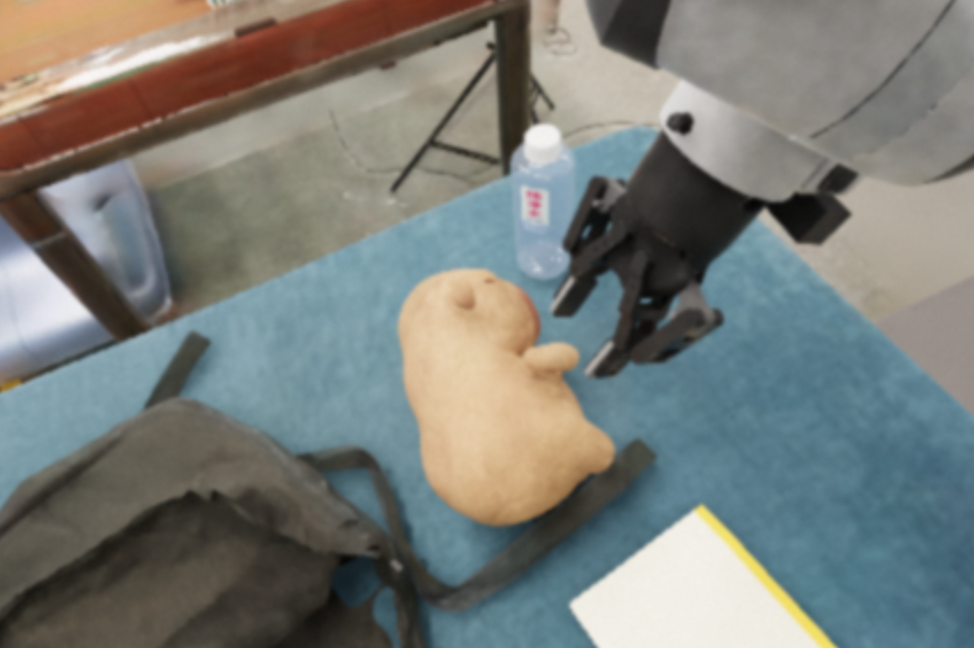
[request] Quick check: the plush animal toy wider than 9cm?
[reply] yes
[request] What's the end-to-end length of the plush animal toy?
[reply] 20.2cm
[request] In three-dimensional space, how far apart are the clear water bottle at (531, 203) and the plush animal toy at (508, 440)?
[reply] 23.4cm
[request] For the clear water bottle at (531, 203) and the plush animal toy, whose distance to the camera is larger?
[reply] the clear water bottle
